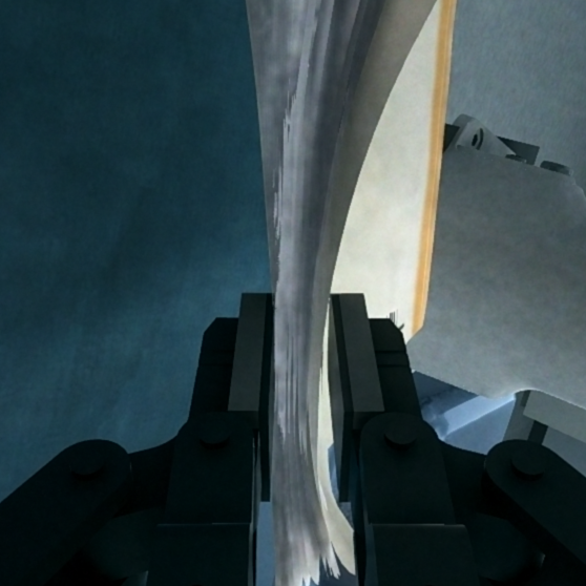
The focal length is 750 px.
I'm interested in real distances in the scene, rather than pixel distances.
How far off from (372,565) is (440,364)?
1.296ft

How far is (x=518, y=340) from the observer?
42.6 centimetres

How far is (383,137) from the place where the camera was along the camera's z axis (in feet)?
0.731

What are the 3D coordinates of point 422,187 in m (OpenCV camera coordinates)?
(0.046, -0.037, 0.265)

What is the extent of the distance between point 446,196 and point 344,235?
0.795 ft

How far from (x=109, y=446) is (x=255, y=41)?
0.064m

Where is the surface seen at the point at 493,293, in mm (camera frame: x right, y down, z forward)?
(114, 0, 428)

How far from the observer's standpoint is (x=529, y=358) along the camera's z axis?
1.403 feet

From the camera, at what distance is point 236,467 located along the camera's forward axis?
110mm

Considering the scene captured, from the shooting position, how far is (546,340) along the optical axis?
0.415 meters

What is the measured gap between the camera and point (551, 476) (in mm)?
109

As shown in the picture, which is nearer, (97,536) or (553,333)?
(97,536)

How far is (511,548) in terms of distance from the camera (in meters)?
0.112

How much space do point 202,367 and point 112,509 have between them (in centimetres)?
3.6

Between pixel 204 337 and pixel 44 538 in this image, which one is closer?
pixel 44 538

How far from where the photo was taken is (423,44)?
22.9 cm

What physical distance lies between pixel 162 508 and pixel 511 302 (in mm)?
343

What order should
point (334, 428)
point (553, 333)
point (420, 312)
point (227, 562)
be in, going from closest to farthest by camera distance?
point (227, 562)
point (334, 428)
point (420, 312)
point (553, 333)

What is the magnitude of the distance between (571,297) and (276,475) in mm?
277

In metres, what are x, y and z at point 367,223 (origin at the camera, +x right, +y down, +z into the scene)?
(0.023, -0.022, 0.236)

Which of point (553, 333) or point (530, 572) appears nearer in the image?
point (530, 572)

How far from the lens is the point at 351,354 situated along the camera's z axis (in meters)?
0.134

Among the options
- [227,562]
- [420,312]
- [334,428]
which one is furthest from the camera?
[420,312]
